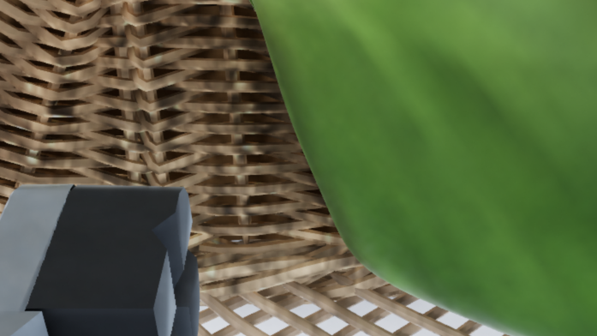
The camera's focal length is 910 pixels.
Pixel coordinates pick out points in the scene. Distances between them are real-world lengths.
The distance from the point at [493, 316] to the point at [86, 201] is 11 centimeters.
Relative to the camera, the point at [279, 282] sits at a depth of 20 centimeters.
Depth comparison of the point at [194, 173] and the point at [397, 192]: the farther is the point at [194, 173].
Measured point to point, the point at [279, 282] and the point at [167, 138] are 4 centimeters apart.
